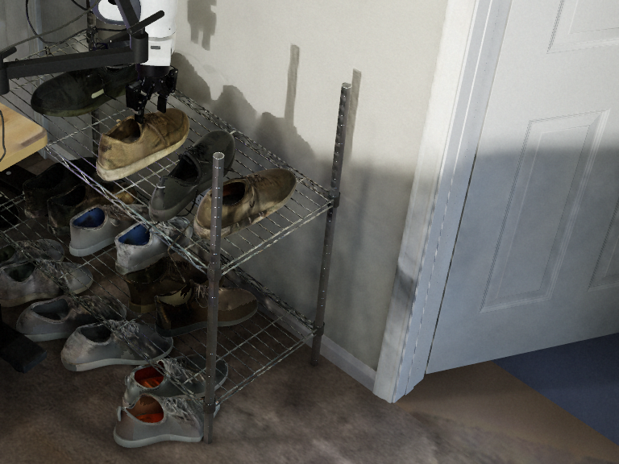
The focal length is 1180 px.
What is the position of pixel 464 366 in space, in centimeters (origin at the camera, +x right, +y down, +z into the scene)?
(41.5, 36.1, 315.6)

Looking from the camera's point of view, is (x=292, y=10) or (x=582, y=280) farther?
(x=582, y=280)

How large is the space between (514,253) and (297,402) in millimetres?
665

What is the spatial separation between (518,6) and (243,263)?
115.9cm

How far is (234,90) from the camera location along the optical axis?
2.912m

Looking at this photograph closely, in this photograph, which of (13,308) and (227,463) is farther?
(13,308)

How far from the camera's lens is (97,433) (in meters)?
2.874

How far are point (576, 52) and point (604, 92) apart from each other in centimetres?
15.6

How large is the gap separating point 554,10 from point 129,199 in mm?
1353

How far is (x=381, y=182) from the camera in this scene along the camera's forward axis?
2693 millimetres

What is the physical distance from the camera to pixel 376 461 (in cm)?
289.0

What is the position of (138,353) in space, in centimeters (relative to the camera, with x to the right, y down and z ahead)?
(-42.3, 29.9, 291.5)

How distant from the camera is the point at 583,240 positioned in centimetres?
296.5

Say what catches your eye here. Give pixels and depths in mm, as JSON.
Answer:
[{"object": "running shoe", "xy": [138, 428], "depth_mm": 2816}, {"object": "dark brown shoe", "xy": [178, 315], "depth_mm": 2909}, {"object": "wire shoe rack", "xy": [329, 234], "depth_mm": 2800}]

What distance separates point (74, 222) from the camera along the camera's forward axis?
311.7 cm

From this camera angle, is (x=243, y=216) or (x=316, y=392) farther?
(x=316, y=392)

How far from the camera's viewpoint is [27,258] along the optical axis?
313.3 centimetres

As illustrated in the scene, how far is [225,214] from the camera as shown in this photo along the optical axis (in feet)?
8.333
